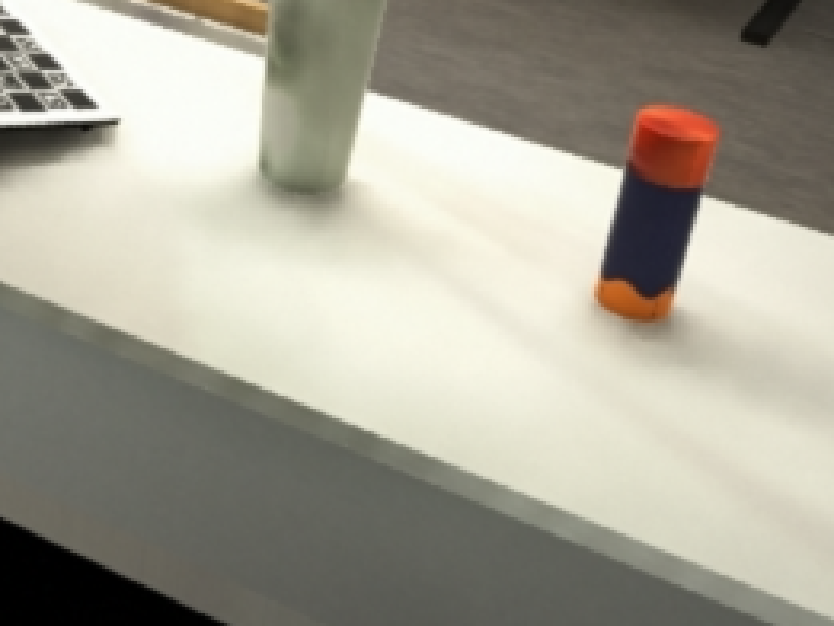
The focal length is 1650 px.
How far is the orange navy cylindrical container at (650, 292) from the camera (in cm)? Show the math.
Actual span ≈ 14.4 cm
Edges: (629, 319), (682, 109)
Apparent span = √((682 - 629)² + (319 - 109)²) = 217 px
Distance = focal length · actual span / apparent span = 1650 · 14.4 / 217 = 109.5 cm
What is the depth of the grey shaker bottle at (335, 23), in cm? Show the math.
Actual span ≈ 7.8 cm
Edges: (269, 19), (379, 26)
Apparent span = √((379 - 269)² + (26 - 19)²) = 110 px
Distance = focal length · actual span / apparent span = 1650 · 7.8 / 110 = 117.0 cm
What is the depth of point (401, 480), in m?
0.747
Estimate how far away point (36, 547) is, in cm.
90.0
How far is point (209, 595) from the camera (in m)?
0.831
